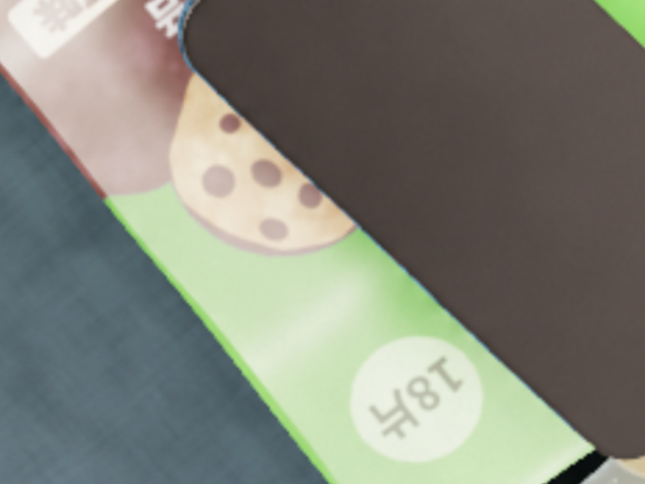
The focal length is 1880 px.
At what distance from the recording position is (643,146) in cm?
31.8

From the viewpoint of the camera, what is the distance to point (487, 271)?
1.046 ft

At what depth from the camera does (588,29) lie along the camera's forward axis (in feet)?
1.027

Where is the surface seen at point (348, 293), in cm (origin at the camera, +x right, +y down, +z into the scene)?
(0.5, 0.9, 34.1)

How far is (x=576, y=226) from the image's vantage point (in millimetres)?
319

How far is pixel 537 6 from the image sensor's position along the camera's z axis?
1.021 ft

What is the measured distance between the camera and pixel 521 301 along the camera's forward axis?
0.321 meters

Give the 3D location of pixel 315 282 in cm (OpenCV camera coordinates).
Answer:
(-0.1, 0.7, 34.0)

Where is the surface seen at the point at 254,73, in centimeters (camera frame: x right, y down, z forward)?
(-1.1, -2.7, 30.7)

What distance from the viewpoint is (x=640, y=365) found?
1.067 feet

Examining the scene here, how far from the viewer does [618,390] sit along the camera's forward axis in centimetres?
32.6

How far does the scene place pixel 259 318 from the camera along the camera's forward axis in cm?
34.0
